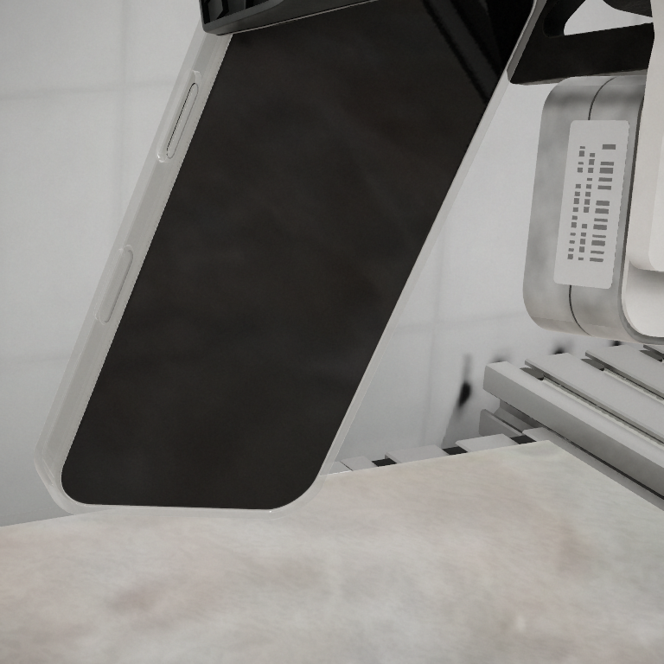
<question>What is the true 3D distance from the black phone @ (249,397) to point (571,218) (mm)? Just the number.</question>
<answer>152</answer>
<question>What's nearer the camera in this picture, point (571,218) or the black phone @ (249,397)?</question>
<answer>point (571,218)</answer>
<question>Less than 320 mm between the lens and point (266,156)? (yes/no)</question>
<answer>no</answer>
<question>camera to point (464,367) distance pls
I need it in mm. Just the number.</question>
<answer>765</answer>
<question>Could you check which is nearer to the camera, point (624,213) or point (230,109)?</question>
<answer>point (624,213)</answer>
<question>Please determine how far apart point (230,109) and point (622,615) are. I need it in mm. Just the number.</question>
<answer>233</answer>
